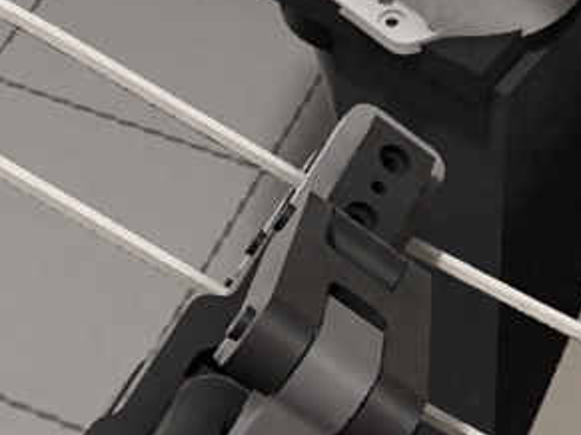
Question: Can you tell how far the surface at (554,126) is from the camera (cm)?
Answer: 96.6cm

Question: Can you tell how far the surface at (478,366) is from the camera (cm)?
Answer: 113.8cm

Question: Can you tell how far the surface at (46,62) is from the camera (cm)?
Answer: 193.8cm

